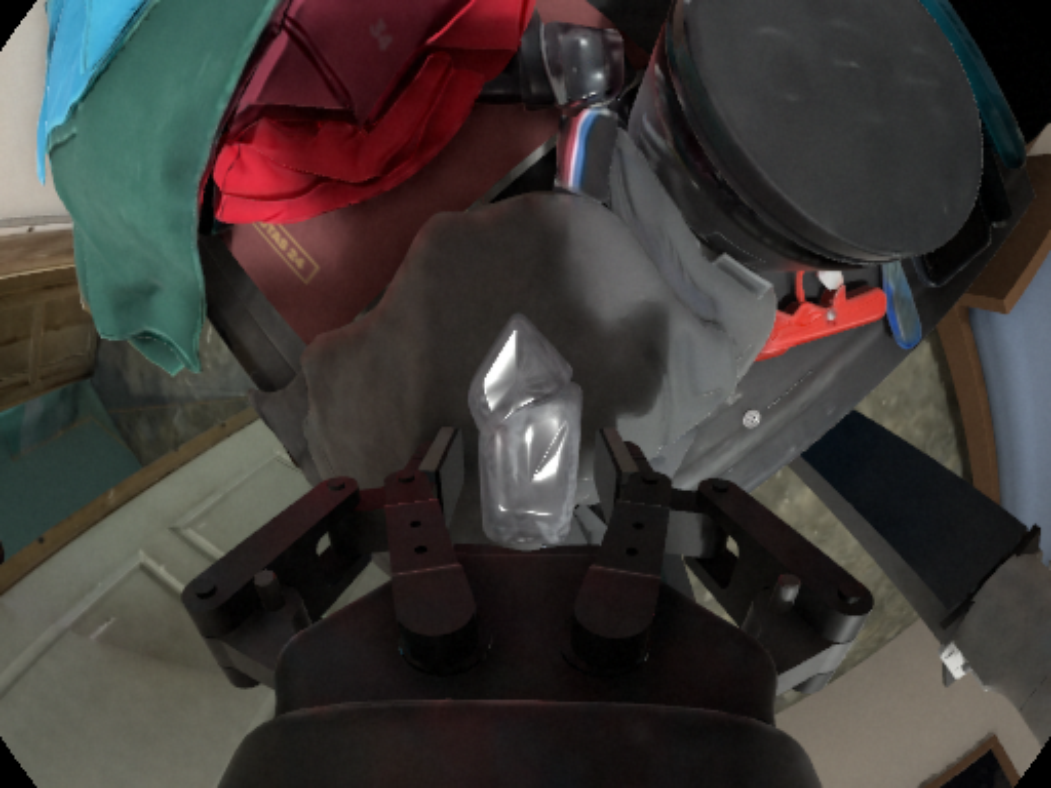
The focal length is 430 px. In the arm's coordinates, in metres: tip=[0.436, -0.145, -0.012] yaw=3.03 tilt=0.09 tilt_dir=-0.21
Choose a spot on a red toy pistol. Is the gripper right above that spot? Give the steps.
Red toy pistol: at (801, 312)
Spot straight below the gripper: (531, 446)
Error right in the picture ≈ 0.138 m
Error up in the picture ≈ 0.051 m
Picture right, in the arm's axes = (cos(yaw), sin(yaw)) = (cos(3.03), sin(3.03)) = (-0.994, 0.111)
Picture up, in the arm's axes = (-sin(yaw), cos(yaw)) = (-0.111, -0.994)
Move = error right * picture right + error up * picture up = 0.138 * (-0.994, 0.111) + 0.051 * (-0.111, -0.994) = (-0.143, -0.035) m
Target = tip + move = (0.436, -0.145) + (-0.143, -0.035) = (0.293, -0.180) m
Length of the move = sqrt((-0.143)^2 + (-0.035)^2) = 0.147 m
Lined up (within 0.02 m)? 0.147 >= 0.02, so no
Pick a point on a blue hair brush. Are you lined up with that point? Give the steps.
Blue hair brush: at (898, 298)
Spot straight below the gripper: (531, 446)
Error right in the picture ≈ 0.211 m
Error up in the picture ≈ 0.066 m
Picture right, in the arm's axes = (cos(yaw), sin(yaw)) = (cos(3.03), sin(3.03)) = (-0.994, 0.111)
Picture up, in the arm's axes = (-sin(yaw), cos(yaw)) = (-0.111, -0.994)
Move = error right * picture right + error up * picture up = 0.211 * (-0.994, 0.111) + 0.066 * (-0.111, -0.994) = (-0.217, -0.042) m
Target = tip + move = (0.436, -0.145) + (-0.217, -0.042) = (0.219, -0.187) m
Length of the move = sqrt((-0.217)^2 + (-0.042)^2) = 0.221 m
Lined up (within 0.02 m)? 0.221 >= 0.02, so no
